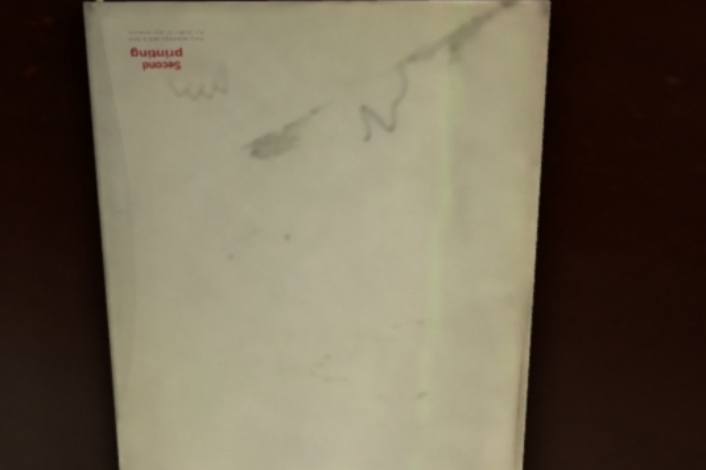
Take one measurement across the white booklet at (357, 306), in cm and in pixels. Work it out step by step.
Physical span ≈ 12.3 cm
Edge pixels: (106, 304), (531, 309)
Span in pixels = √((531 - 106)² + (309 - 304)²) = 425 px
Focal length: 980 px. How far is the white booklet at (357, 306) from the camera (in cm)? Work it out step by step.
Depth = focal length · physical span / span in pixels = 980 · 12.3 / 425 = 28.4 cm
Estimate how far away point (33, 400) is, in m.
0.306
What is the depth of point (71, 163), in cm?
28.2
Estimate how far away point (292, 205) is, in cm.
27.5
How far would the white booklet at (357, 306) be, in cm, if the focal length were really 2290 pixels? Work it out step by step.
Depth = focal length · physical span / span in pixels = 2290 · 12.3 / 425 = 66.3 cm
